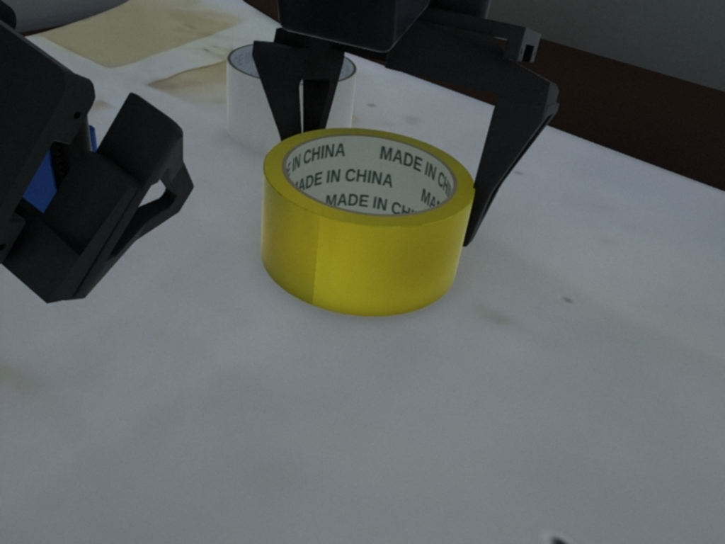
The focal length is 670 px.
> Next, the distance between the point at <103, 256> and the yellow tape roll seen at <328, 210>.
About 92 mm
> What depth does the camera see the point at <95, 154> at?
About 207 mm
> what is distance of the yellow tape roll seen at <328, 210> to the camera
About 271 mm
